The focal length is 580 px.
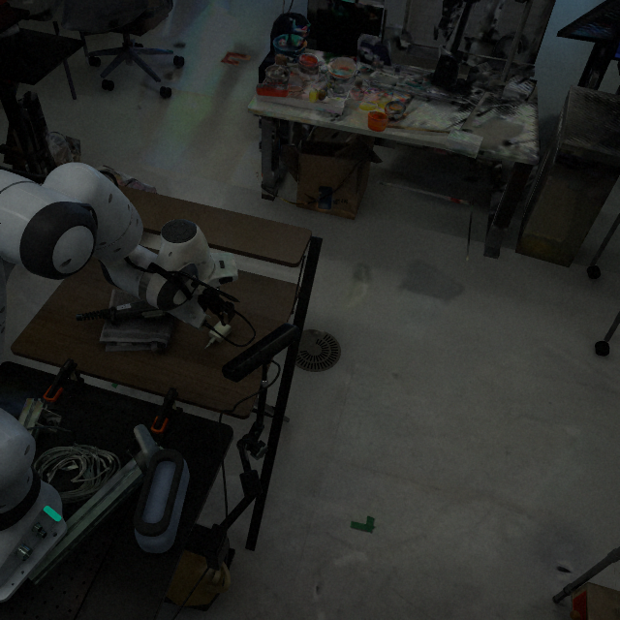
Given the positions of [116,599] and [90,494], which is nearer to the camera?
[116,599]

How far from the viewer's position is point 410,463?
208.5cm

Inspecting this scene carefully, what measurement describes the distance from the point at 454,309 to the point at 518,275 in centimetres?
41.2

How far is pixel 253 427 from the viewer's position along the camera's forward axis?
1232 millimetres

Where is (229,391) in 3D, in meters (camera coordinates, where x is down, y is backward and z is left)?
(0.197, -1.407, 0.195)

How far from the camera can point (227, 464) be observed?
2042 mm

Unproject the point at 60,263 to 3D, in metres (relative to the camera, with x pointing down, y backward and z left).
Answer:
(-0.060, -0.752, 0.321)

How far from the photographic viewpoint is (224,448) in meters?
1.305

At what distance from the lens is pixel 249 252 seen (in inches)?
60.76

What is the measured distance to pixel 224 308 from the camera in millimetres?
1338

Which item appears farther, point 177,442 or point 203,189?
point 203,189

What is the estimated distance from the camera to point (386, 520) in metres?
1.944

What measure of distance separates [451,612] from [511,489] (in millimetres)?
481

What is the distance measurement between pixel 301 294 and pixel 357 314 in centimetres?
93.0

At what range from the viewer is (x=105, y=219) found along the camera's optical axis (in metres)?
0.870

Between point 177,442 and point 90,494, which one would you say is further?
point 177,442

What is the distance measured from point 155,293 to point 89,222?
1.169 feet
